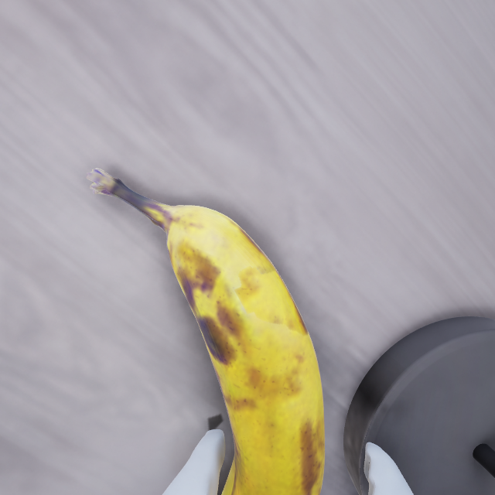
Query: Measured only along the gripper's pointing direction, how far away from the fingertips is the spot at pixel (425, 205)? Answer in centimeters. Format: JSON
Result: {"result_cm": 2.8}
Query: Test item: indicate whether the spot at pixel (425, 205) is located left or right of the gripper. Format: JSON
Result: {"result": "right"}
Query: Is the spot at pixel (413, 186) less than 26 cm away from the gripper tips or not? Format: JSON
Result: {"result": true}
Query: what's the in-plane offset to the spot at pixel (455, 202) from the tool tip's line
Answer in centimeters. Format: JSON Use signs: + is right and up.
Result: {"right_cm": 9.2, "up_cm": 9.4}
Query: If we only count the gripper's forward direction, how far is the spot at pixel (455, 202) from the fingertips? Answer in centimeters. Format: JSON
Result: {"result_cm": 3.0}
